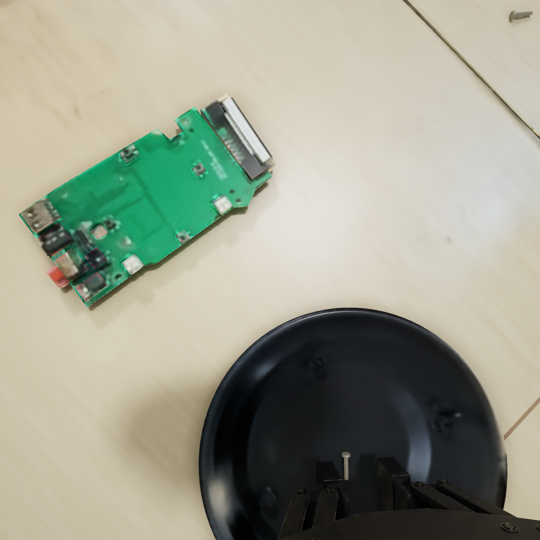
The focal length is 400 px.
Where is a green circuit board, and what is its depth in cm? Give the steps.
Position in the image: (187, 194)
Opposite edges: (52, 260), (255, 131)
Apparent size = √((255 − 52)² + (260 − 131)²) = 241 px
True size ≈ 11.9 cm
Distance = focal length × true size / apparent size = 400 × 11.9 / 241 = 19.8 cm
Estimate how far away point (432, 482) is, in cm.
20.6
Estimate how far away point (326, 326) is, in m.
0.200
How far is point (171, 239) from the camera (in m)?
0.201
